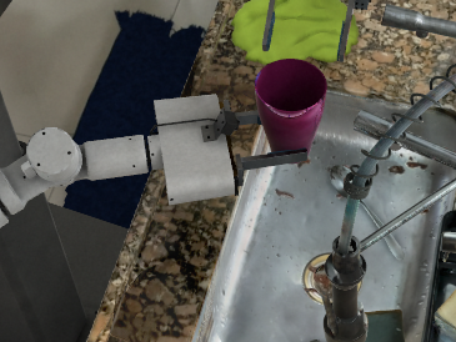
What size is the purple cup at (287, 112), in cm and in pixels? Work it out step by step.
Physical span ≈ 12.2 cm
Endpoints: (284, 150), (293, 58)
Span in pixels = √((293 − 284)² + (150 − 58)²) = 92 px
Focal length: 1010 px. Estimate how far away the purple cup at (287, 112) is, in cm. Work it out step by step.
Distance from the camera = focal length × physical span ÷ span in pixels = 1010 × 12.2 ÷ 92 = 133.9 cm
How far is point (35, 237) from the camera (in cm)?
164.1
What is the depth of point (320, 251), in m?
1.598
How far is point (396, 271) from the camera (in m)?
1.575
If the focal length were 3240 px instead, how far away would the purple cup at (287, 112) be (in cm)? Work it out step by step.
Distance from the camera = focal length × physical span ÷ span in pixels = 3240 × 12.2 ÷ 92 = 429.7 cm
